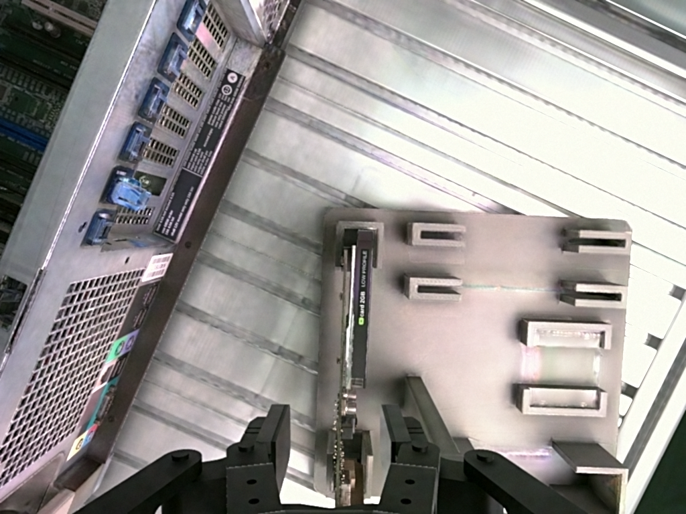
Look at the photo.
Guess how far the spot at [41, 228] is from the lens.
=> 19.5 centimetres
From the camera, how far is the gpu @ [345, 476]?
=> 30.1 centimetres
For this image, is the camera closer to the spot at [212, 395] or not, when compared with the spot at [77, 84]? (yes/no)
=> no
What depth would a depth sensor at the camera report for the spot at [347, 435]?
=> 29.5 centimetres
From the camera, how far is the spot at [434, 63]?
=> 36.3 centimetres
